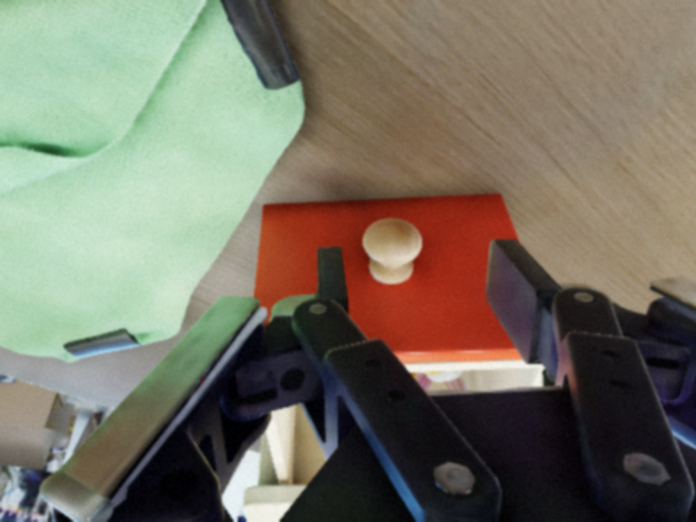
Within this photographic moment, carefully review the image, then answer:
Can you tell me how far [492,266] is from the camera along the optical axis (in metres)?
0.167

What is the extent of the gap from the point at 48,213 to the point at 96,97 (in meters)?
0.079

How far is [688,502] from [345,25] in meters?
0.177

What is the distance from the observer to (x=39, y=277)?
0.287 metres

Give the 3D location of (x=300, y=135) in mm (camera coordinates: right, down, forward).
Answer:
(-21, -54, 231)

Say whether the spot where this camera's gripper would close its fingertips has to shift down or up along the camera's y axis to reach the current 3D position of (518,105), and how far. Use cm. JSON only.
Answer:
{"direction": "up", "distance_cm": 6.6}

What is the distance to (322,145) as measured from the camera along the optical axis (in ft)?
0.772

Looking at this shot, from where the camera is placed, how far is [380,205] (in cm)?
25.5

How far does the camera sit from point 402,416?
8.4 centimetres

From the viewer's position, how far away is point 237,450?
113 mm

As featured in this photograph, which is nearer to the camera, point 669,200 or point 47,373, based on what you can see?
point 669,200

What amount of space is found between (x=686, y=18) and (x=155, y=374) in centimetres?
21.9

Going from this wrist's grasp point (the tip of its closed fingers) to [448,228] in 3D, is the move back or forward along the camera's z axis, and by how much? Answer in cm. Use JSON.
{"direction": "forward", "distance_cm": 7.0}

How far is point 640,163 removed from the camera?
0.826ft

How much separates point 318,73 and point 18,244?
0.595 ft

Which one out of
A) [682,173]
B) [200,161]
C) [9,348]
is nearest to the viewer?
[200,161]

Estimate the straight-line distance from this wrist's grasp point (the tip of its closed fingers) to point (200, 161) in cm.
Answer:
11.5

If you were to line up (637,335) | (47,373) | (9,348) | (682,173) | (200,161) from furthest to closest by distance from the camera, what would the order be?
(47,373) → (9,348) → (682,173) → (200,161) → (637,335)

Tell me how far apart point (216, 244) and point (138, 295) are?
63 millimetres

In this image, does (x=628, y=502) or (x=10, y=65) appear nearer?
(x=628, y=502)

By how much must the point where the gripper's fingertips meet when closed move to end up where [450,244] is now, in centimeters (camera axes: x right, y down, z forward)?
(2.3, -0.9, 6.3)

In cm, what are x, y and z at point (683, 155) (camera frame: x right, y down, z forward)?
(14.9, -4.7, 25.0)

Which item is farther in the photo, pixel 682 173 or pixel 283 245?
pixel 682 173

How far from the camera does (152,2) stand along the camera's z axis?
0.174 metres

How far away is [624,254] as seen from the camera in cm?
29.7

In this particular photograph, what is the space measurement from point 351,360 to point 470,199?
17.6cm

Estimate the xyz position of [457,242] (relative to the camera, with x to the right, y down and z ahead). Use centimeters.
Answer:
(4.7, -0.8, 23.6)
